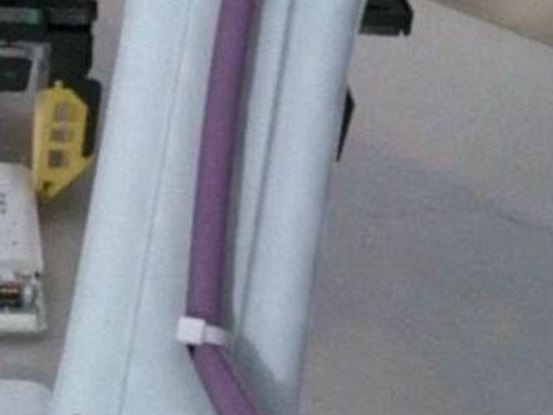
Work out how far point column 371, row 264 is from the camera's viewpoint. [centimetres] Number only.
77.7

Is point column 80, row 103 less than 94 centimeters away from where the picture was taken? (yes/no)
Yes

How far away does point column 170, row 135 sit from the point where this was shot? [centimetres] Number only.
31.4

Tell me the distance between the camera and point column 291, row 238. [centimetres] Number only.
31.3

